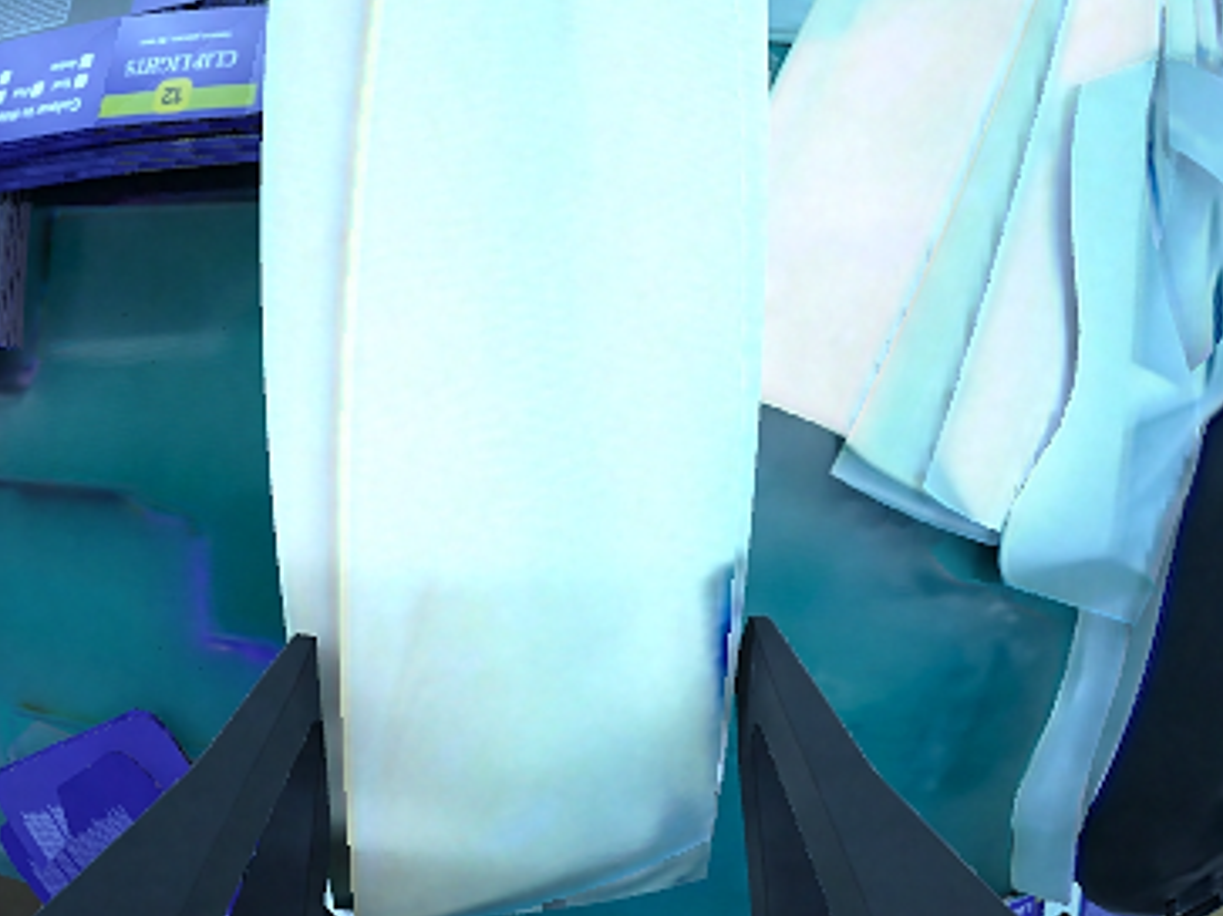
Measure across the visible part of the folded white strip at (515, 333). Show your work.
Real size: about 6.9 cm
Endpoints: (263, 333), (763, 333)
Size in the image = 763 - 263 = 500 px
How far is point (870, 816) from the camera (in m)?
0.070
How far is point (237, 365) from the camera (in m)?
0.223
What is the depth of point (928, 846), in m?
0.065
